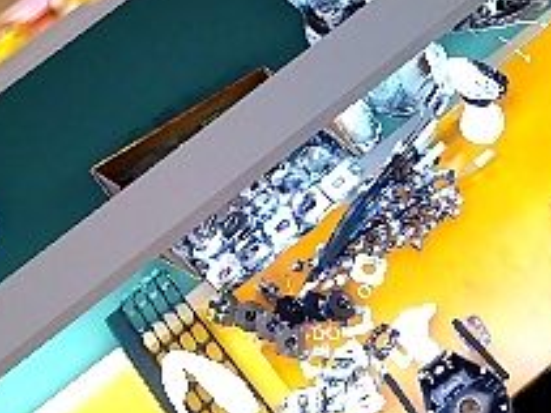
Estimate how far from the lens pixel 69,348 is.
About 6.7ft
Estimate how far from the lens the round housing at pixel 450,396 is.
About 6.0ft
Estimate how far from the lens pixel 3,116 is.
About 7.3ft
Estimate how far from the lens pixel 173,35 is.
About 7.2ft
